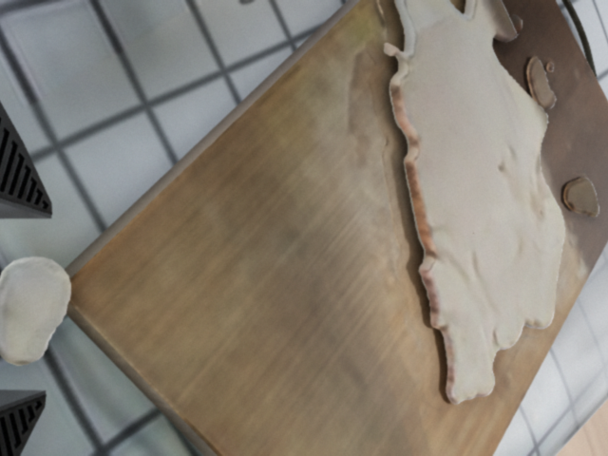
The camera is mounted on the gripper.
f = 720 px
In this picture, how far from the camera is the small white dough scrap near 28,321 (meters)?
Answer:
Approximately 0.219 meters.
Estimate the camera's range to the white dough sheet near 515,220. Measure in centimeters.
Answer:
Maybe 35.0 centimeters.
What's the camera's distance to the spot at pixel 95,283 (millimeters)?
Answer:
231 millimeters from the camera.
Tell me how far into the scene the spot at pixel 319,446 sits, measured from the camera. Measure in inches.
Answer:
Around 10.9 inches.
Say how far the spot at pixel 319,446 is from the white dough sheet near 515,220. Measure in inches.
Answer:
Approximately 5.9 inches.
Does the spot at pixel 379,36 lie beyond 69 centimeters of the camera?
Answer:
Nope
